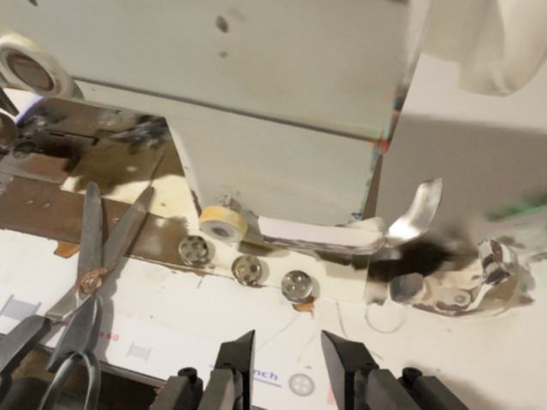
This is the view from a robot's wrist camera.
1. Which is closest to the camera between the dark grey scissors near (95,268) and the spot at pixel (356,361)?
the spot at pixel (356,361)
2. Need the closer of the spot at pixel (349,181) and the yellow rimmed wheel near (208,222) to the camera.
the spot at pixel (349,181)
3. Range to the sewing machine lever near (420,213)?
9.7 inches
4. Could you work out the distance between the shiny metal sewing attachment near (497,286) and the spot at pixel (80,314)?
12.6 inches
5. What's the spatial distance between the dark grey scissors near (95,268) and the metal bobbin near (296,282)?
6.5 inches
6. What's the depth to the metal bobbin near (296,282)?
11.7 inches
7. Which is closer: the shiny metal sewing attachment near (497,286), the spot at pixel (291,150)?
the spot at pixel (291,150)
